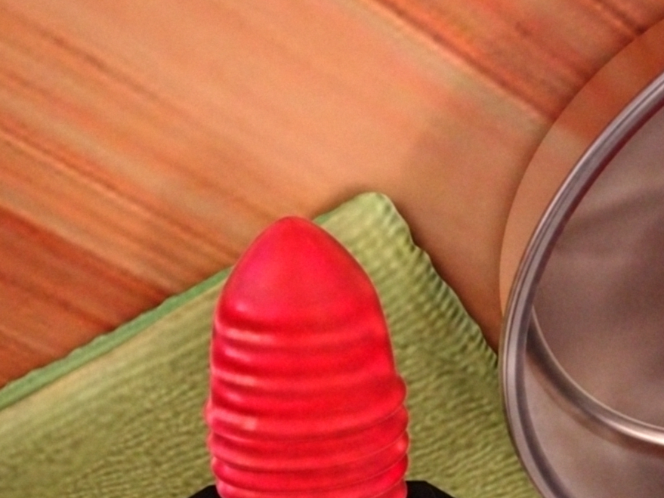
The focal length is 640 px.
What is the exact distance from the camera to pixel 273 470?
7.2cm

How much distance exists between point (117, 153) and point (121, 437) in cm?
5.2

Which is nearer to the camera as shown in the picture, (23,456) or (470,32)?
(470,32)

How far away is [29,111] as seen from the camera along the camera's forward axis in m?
0.10

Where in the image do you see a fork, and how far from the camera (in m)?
(298, 378), 0.070 m

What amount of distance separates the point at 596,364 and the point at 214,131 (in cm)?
7.8

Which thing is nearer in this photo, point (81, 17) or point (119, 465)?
point (81, 17)

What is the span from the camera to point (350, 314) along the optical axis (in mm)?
70

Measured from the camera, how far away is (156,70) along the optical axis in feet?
0.32

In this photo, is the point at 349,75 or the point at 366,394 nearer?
the point at 366,394

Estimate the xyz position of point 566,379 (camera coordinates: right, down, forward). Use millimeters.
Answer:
(43, 24, 116)

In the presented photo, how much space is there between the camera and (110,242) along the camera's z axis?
110 mm

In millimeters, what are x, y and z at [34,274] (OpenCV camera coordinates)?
(-51, 4, 113)

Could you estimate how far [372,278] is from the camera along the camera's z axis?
102mm

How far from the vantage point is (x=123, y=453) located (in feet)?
0.40

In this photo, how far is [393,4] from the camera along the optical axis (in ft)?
0.30

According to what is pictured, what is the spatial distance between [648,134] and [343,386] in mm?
62
